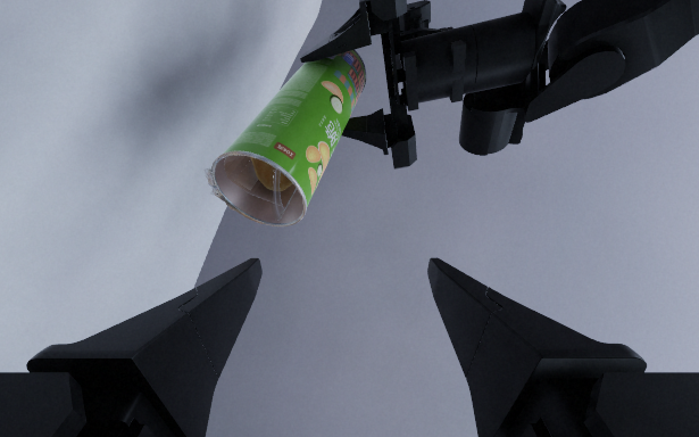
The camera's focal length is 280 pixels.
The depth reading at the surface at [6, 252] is 16 centimeters.
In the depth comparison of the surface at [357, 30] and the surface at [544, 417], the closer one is the surface at [544, 417].
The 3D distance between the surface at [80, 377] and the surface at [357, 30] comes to 26 centimeters.
